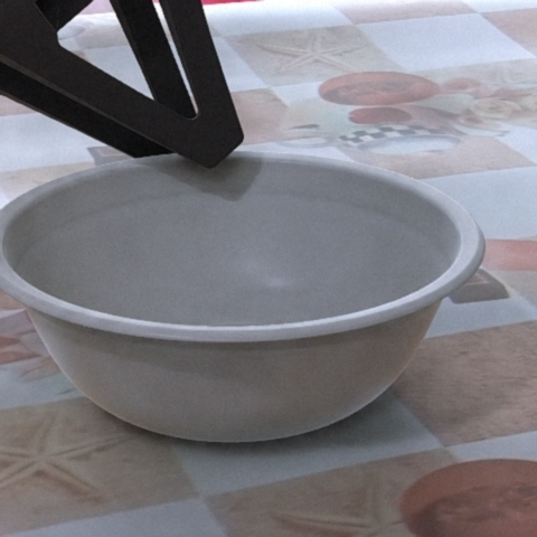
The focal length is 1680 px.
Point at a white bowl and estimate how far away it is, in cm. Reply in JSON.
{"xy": [167, 251], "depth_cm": 50.6}
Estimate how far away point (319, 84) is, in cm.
74.0
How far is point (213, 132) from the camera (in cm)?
49.4
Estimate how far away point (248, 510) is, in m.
0.410
